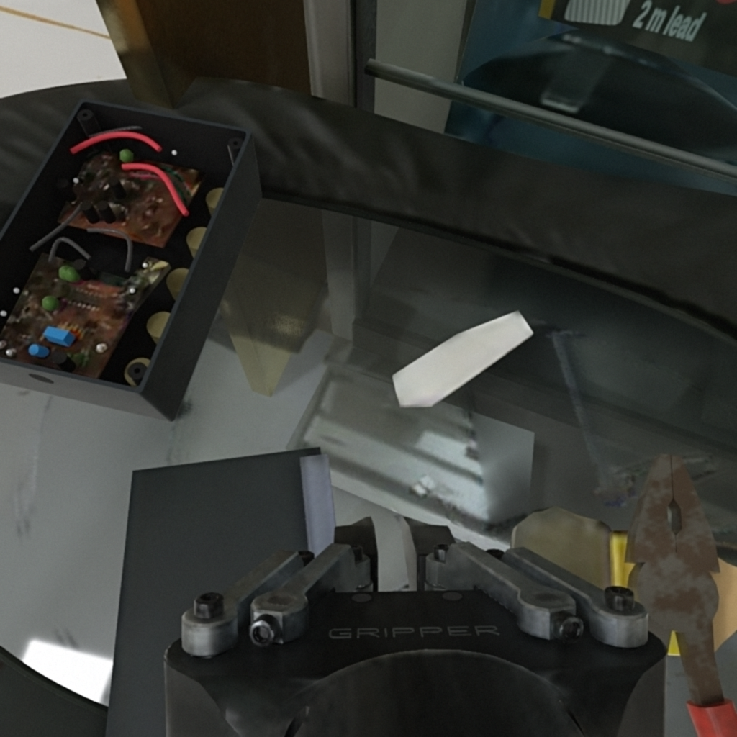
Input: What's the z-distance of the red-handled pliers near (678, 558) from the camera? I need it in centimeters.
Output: About 24.2 centimetres
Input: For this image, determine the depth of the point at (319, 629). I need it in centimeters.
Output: About 12.2 centimetres
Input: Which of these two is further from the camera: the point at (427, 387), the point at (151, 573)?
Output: The point at (427, 387)
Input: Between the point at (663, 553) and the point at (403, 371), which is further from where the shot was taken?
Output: The point at (403, 371)
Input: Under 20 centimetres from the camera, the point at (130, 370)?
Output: No
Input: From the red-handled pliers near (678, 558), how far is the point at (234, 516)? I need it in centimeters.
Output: About 18.0 centimetres
